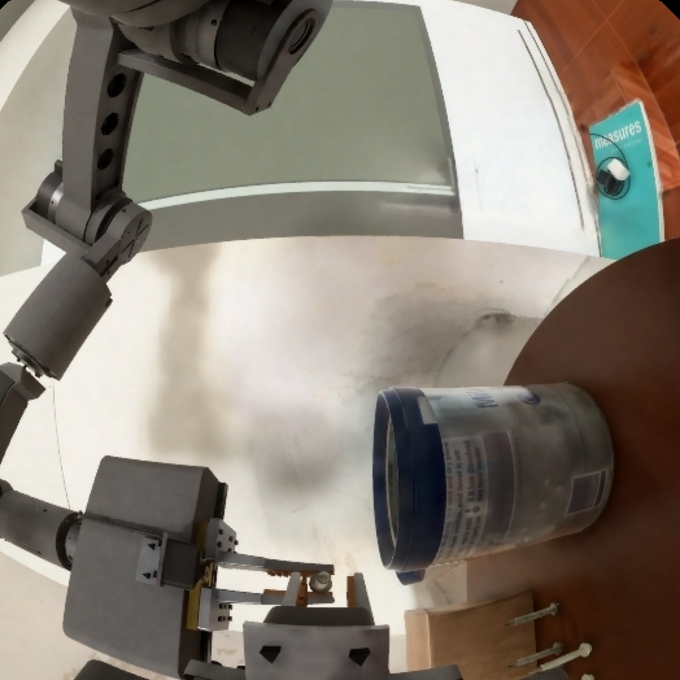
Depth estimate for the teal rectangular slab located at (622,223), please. 30.5 in
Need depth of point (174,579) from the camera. 4.3 in
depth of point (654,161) 22.5 in
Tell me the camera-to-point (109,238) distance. 10.1 in
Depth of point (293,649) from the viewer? 1.6 in
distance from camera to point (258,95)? 6.4 in
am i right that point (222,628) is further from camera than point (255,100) Nope
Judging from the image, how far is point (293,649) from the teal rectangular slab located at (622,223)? 50.5 in
